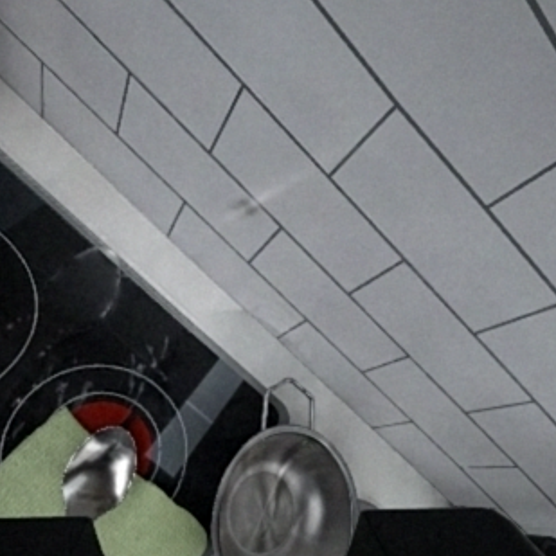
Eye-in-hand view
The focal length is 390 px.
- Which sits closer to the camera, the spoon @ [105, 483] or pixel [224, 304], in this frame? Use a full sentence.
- When the spoon @ [105, 483] and pixel [224, 304] are compared by distance to the camera, the closer is the spoon @ [105, 483].
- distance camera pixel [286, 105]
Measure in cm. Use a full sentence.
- Relative to the camera, pixel [286, 105] sits at a depth of 17.5 cm.
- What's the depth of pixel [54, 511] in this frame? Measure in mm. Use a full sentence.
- From where the picture was taken, pixel [54, 511] is about 145 mm away.
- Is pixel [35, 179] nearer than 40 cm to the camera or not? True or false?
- True
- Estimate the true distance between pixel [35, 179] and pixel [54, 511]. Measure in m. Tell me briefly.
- From pixel [35, 179] to pixel [54, 511] it is 0.184 m.
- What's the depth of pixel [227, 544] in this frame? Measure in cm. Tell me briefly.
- From the lens, pixel [227, 544] is about 17.7 cm away.
